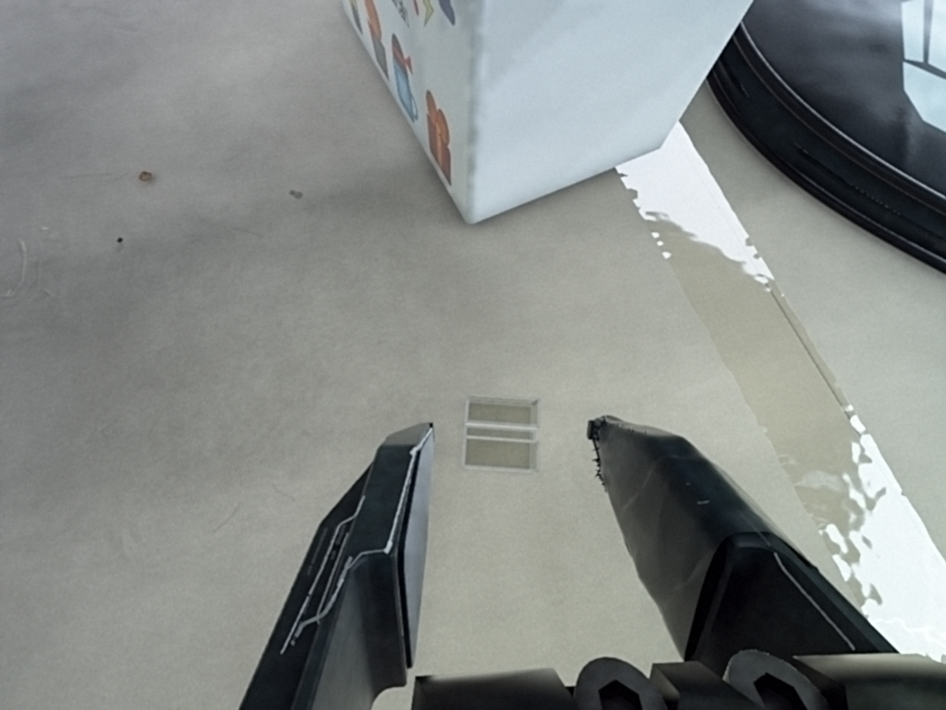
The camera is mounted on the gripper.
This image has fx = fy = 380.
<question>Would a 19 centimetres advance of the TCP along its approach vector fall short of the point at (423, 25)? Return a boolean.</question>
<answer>False</answer>
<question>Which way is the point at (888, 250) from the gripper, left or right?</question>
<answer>Right</answer>
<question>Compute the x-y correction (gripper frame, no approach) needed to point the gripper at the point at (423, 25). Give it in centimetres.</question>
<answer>2.5 centimetres to the left, 11.9 centimetres up</answer>
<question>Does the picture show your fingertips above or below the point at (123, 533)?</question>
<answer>Above</answer>
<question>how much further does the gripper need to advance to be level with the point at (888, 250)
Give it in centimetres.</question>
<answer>10.1 centimetres</answer>
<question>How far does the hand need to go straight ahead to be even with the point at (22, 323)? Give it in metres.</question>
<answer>0.077 metres</answer>
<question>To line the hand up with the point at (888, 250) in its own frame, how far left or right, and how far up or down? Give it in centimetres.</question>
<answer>20.8 centimetres to the right, 3.8 centimetres up</answer>
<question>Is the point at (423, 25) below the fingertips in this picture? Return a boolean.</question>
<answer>False</answer>
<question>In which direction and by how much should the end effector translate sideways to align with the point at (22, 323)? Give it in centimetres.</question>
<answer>20.5 centimetres to the left</answer>
